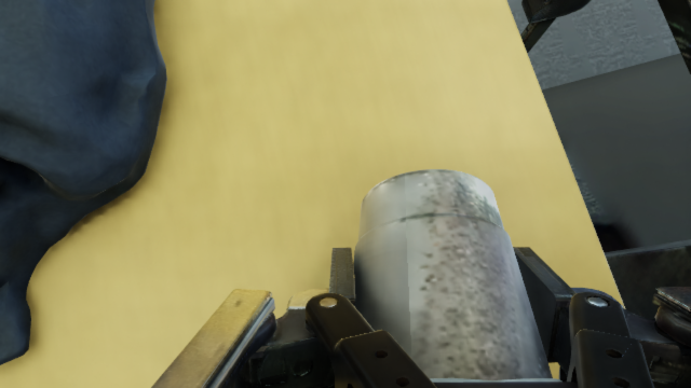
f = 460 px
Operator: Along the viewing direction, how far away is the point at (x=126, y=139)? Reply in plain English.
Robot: The camera sees the point at (x=126, y=139) at a depth of 19.8 cm.
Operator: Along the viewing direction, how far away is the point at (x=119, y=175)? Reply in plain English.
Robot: The camera sees the point at (x=119, y=175) at a depth of 19.8 cm.
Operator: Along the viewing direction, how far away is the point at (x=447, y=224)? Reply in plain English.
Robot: The camera sees the point at (x=447, y=224) at a depth of 13.5 cm.
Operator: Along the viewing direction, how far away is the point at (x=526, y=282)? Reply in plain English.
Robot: The camera sees the point at (x=526, y=282) at a depth of 14.4 cm.
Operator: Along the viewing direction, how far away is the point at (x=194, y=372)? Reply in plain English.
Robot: The camera sees the point at (x=194, y=372) at a depth of 8.5 cm.
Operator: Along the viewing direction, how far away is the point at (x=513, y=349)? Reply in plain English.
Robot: The camera sees the point at (x=513, y=349) at a depth of 11.7 cm.
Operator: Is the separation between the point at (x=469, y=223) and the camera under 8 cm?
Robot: No
